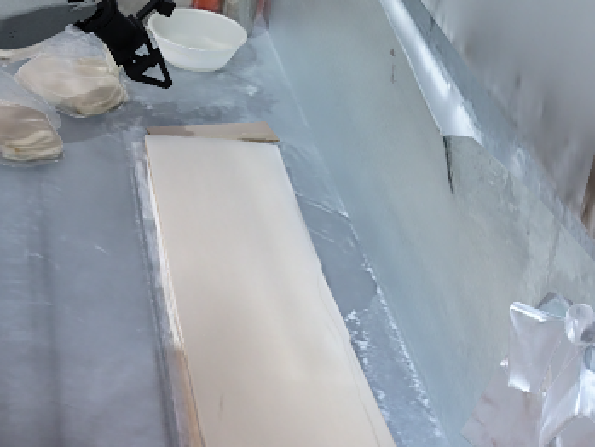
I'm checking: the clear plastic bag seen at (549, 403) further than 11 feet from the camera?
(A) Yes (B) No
B
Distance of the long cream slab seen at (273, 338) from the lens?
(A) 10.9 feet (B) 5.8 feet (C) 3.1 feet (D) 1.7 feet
B
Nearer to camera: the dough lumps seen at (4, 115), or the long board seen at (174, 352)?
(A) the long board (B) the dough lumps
A
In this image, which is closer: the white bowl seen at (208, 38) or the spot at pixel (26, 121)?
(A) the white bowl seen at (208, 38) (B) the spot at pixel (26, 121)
B
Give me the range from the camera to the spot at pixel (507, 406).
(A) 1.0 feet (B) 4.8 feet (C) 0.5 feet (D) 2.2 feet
B
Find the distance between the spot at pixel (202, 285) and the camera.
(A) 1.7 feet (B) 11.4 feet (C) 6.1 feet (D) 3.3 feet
C
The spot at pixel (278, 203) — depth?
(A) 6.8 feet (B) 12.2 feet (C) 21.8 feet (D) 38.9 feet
A
